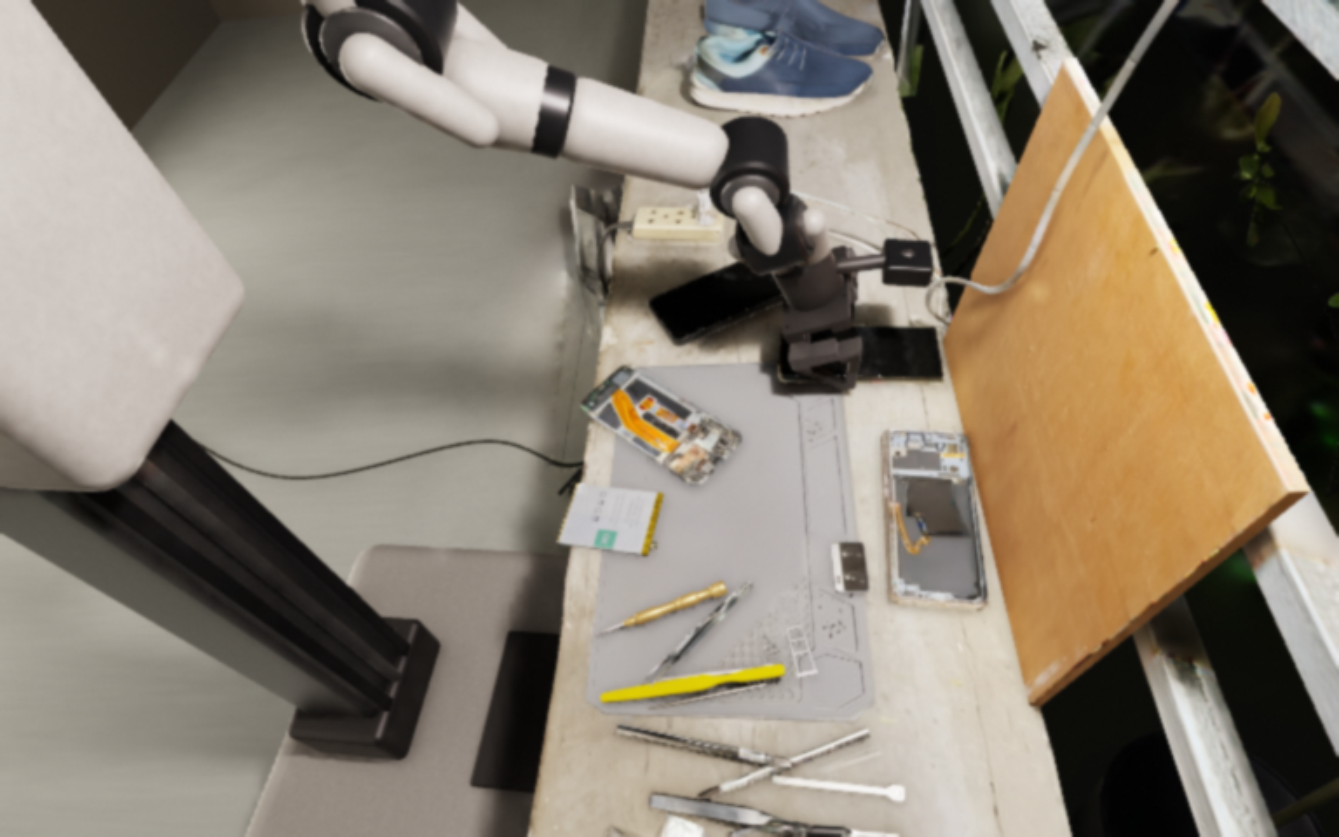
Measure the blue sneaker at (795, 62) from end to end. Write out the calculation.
Physical size ≈ 26.4 cm
Endpoints: (694, 55), (871, 68)
Size in the image = √((871 − 694)² + (68 − 55)²) = 177 px
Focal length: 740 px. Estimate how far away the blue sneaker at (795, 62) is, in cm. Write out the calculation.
Depth = focal length × physical size ÷ size in the image = 740 × 26.4 ÷ 177 = 110.4 cm
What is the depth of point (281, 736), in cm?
118.8
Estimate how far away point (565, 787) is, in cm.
56.9
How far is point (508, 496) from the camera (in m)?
1.421
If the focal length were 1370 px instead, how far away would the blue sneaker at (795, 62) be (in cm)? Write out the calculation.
Depth = focal length × physical size ÷ size in the image = 1370 × 26.4 ÷ 177 = 204.3 cm
